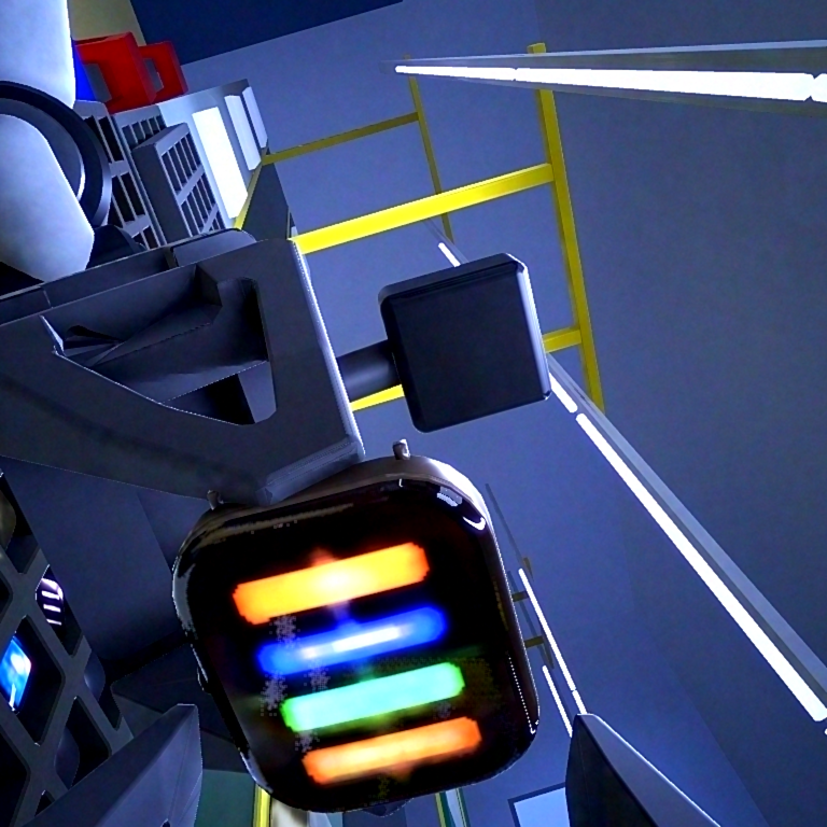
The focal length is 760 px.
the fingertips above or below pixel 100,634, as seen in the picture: below
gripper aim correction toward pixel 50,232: left 105 millimetres / up 53 millimetres
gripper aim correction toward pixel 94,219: left 104 millimetres / up 54 millimetres
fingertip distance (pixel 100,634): 77 millimetres
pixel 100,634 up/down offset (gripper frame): down 15 millimetres
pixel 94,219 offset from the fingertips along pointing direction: 184 millimetres
